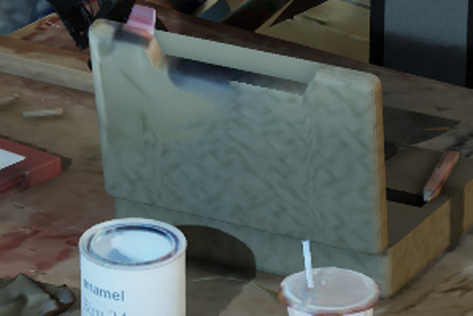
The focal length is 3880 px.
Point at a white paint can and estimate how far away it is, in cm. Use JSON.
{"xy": [154, 251], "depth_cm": 404.4}
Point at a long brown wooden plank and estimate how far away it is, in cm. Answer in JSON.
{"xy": [69, 69], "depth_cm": 459.0}
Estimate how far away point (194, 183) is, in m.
4.118
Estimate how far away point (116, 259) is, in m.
4.052
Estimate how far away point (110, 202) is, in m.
4.335
